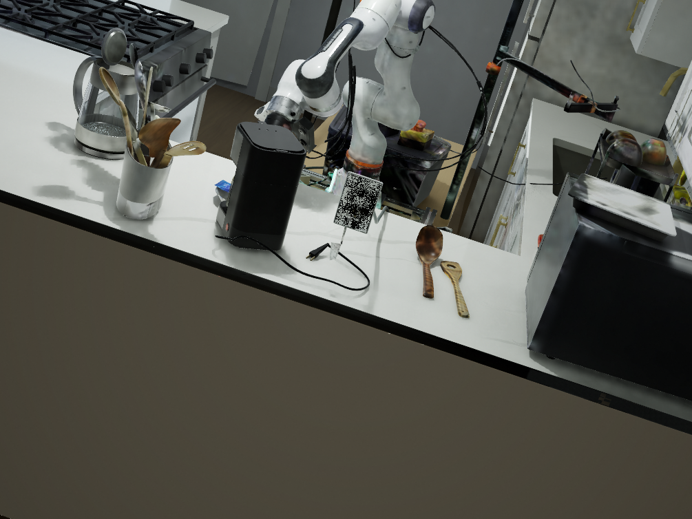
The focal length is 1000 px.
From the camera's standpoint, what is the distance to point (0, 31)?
10.826ft

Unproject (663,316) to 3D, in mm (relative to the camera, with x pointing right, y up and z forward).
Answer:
(688, -124, 2148)

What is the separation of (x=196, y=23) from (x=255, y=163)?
2.034 meters

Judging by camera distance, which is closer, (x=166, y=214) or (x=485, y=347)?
(x=485, y=347)

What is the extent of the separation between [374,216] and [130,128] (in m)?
0.624

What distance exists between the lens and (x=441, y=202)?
3.509 meters

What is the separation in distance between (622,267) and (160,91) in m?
1.879

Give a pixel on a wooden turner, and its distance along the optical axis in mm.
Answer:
(155,135), 2204 mm

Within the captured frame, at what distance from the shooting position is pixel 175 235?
7.541ft

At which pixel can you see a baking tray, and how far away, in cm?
(633, 212), 217.4 cm

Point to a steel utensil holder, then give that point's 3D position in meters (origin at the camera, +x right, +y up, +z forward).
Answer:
(136,185), at (-0.477, 0.169, 2.279)

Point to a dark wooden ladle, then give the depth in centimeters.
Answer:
(432, 241), 258.0 centimeters

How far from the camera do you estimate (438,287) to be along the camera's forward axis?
2434 mm

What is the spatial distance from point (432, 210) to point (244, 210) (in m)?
1.162

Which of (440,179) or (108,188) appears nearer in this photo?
(108,188)

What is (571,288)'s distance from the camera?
7.067 feet

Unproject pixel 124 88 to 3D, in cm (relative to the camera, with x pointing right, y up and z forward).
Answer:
(-55.8, 43.1, 252.2)

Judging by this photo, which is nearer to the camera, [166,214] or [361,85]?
[166,214]

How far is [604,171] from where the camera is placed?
404.2cm

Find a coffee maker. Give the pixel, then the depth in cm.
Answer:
[257, 161], 223.6 cm

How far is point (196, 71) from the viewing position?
3.935 metres

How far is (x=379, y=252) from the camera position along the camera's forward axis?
252.6 cm

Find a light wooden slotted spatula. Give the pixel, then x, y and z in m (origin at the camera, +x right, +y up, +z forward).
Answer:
(456, 273), at (0.279, -0.036, 2.518)
